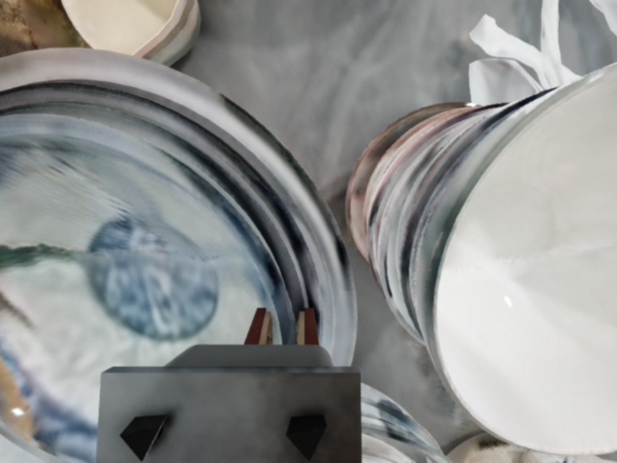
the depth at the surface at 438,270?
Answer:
89 mm
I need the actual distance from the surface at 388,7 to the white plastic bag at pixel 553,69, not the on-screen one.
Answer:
117 mm
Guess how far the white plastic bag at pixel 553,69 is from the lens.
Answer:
210 mm
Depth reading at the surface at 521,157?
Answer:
136 mm
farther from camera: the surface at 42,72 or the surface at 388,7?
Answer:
the surface at 388,7
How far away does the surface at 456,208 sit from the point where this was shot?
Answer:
85 mm
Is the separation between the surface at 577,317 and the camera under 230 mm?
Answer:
yes
